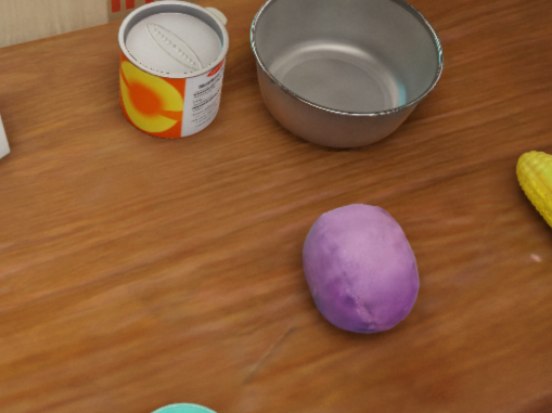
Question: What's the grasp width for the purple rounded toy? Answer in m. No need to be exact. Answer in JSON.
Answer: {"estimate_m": 0.06}

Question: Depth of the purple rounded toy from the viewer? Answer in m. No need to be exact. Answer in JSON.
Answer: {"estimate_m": 0.45}

